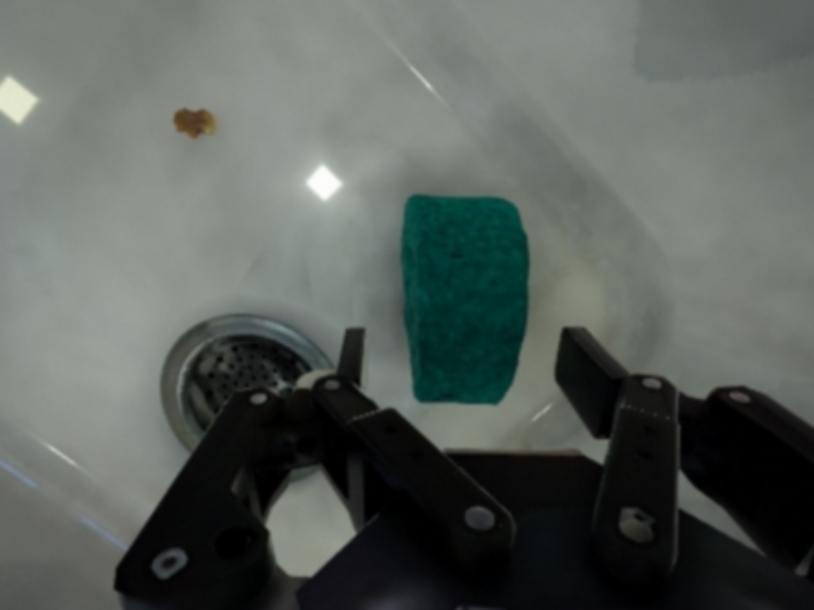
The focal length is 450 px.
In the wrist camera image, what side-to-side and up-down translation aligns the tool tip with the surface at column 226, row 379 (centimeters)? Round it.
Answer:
13 centimeters to the left, 7 centimeters down
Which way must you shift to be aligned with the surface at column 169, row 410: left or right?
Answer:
left
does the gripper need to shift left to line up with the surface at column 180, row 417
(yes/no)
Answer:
yes
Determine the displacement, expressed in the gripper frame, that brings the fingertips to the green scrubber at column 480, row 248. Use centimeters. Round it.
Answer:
1 centimeter to the right, 3 centimeters up, 1 centimeter forward
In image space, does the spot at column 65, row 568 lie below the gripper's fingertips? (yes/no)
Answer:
yes
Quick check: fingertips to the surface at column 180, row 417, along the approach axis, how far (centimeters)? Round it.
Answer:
~8 centimeters
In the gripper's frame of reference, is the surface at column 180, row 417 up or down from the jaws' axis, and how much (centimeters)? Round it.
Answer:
9 centimeters down
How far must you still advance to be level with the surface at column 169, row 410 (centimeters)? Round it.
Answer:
~8 centimeters
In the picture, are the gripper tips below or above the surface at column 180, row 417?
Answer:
above
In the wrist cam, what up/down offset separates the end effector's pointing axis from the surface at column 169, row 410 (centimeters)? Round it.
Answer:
8 centimeters down
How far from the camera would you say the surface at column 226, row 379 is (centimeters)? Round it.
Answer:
~29 centimeters
